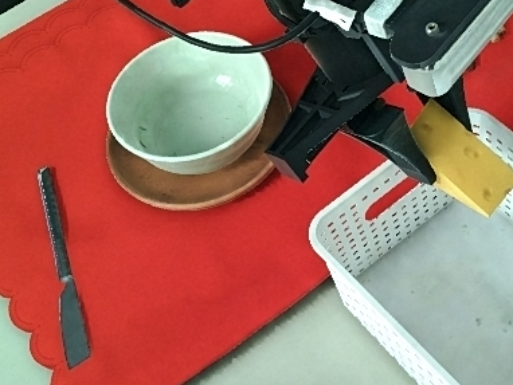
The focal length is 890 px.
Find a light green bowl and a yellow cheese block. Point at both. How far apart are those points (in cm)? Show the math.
Light green bowl: at (169, 129), depth ≈ 71.3 cm
Yellow cheese block: at (434, 133), depth ≈ 51.6 cm
Difference in the image plane ≈ 18.6 cm
Depth difference = 71.3 - 51.6 = 19.7 cm
Distance = sqrt(difference in the image plane^2 + depth difference^2) = sqrt(18.6^2 + 19.7^2) = 27.1 cm
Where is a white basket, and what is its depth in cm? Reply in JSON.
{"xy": [474, 289], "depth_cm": 60.5}
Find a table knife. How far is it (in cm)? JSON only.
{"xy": [71, 311], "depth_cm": 63.6}
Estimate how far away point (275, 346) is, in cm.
60.5
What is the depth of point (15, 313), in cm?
64.3
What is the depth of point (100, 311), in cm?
63.5
